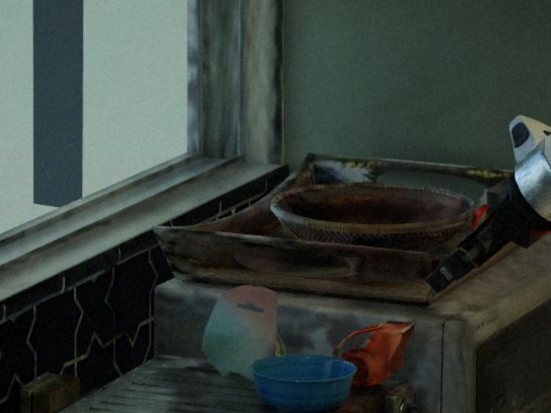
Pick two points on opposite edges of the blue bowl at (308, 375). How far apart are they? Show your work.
True size ≈ 10.5 cm
Edge pixels: (254, 383), (351, 383)
Size in pixels = 351 - 254 = 97 px
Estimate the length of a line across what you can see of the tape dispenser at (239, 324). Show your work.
True size ≈ 10.3 cm
Edge pixels: (235, 287), (247, 378)
Size in pixels = √((247 - 235)² + (378 - 287)²) = 92 px
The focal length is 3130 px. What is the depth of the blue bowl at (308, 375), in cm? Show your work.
Distance = focal length · true size / size in pixels = 3130 · 10.5 / 97 = 338.8 cm
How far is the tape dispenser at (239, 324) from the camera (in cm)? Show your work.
Distance = focal length · true size / size in pixels = 3130 · 10.3 / 92 = 350.4 cm
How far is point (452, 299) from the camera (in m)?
3.663
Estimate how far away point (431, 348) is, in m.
3.570
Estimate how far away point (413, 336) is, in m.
3.578
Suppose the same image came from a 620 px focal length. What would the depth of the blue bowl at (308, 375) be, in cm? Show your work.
Distance = focal length · true size / size in pixels = 620 · 10.5 / 97 = 67.1 cm
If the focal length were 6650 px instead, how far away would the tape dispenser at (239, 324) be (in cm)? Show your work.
Distance = focal length · true size / size in pixels = 6650 · 10.3 / 92 = 744.5 cm
